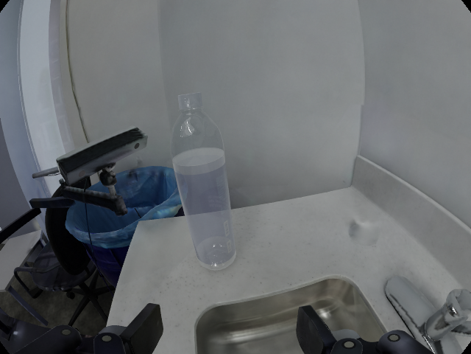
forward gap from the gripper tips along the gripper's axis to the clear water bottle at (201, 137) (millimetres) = 107
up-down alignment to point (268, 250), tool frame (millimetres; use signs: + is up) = -23
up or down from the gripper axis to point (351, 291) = down
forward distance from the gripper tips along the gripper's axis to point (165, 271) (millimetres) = 233
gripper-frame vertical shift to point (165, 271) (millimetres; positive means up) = -62
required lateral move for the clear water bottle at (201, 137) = left
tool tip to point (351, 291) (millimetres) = 306
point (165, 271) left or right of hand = left
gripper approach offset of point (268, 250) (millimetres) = 264
